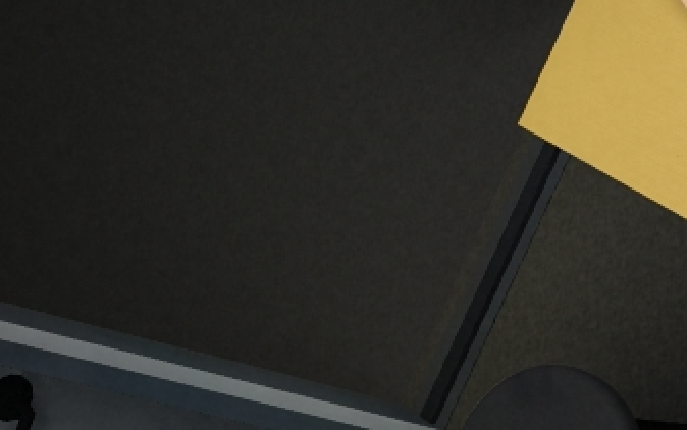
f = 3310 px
What is the range offset of the surface at (626, 263) behind the surface at (653, 133)? -> Around 1.31 meters, I think.
What depth does the camera see the surface at (561, 78) at? -> The surface at (561, 78) sits about 4.83 meters away.
How much distance separates the camera from the surface at (557, 131)? -> I'd say 4.81 meters.
